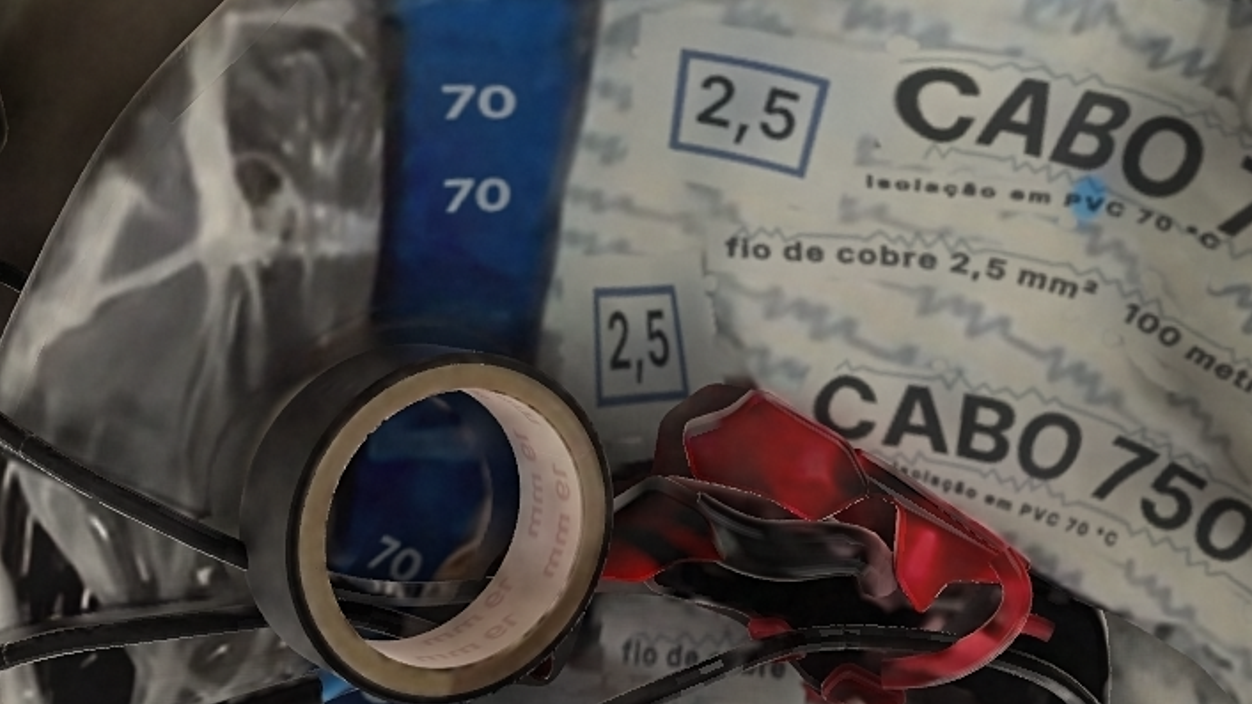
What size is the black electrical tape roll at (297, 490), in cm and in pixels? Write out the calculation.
Real span ≈ 4.3 cm
Opposite edges: (264, 437), (590, 600)
Span in pixels = sqrt((590 - 264)^2 + (600 - 437)^2) = 364 px
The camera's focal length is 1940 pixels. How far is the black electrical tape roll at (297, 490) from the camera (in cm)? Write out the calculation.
Depth = focal length * real span / span in pixels = 1940 * 4.3 / 364 = 22.9 cm
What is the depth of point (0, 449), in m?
0.237
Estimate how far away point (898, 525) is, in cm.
24.8
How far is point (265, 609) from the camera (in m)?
0.227
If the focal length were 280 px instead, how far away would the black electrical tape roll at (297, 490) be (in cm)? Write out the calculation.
Depth = focal length * real span / span in pixels = 280 * 4.3 / 364 = 3.3 cm
